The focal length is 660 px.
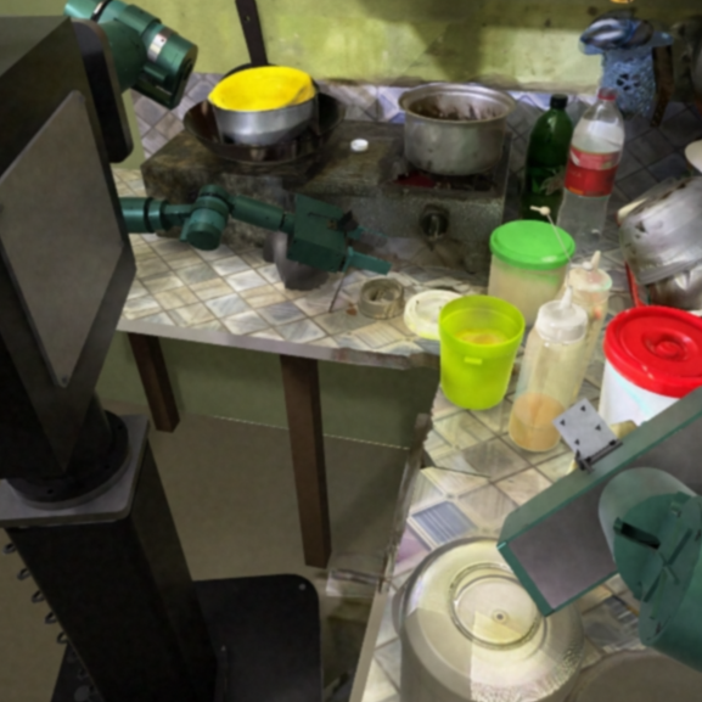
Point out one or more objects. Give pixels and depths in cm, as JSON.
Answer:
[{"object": "lime green container", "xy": [467, 351], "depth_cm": 90.5}, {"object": "gray ring", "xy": [398, 303], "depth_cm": 116.6}, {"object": "black wok", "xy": [335, 112], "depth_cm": 130.5}, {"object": "translucent squeeze bottle", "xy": [560, 369], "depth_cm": 82.0}, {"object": "large steel pot", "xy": [465, 124], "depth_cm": 111.4}]

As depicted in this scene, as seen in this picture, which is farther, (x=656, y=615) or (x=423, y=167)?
(x=423, y=167)

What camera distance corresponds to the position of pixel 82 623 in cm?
86.4

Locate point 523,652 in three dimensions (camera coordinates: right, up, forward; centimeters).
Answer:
(13.1, -22.9, 50.1)

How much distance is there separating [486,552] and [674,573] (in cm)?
38.2

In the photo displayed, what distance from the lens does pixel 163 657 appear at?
0.934m

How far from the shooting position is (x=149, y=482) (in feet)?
2.729

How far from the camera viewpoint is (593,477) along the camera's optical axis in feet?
1.168

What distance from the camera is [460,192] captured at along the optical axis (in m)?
1.150

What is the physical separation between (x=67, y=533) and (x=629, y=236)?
866mm

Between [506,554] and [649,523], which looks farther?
[506,554]

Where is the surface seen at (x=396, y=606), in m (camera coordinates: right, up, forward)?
(0.041, -0.234, 0.607)

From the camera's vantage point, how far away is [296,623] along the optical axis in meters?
1.278

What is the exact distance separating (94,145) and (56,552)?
45.7 centimetres

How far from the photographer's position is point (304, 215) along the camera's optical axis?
1104 mm

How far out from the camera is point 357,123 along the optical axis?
141.5 centimetres

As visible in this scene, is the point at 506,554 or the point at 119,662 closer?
the point at 506,554

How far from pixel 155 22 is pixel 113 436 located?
1.782 ft
